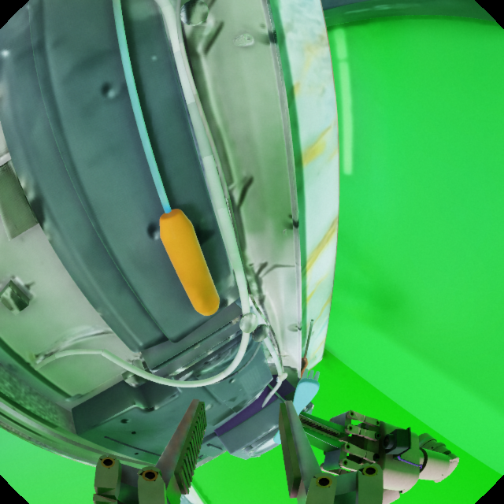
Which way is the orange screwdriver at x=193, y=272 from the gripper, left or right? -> Left.
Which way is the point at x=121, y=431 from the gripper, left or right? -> Left.
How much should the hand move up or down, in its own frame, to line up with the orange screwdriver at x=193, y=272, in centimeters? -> The gripper should go 8.3 cm up.
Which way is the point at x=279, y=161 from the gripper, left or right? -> Right.
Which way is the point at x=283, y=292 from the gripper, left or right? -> Right.
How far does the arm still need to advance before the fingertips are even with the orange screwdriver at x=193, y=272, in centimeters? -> Around 3.9 cm to go.
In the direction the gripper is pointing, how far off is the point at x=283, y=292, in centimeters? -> 15.1 cm forward.
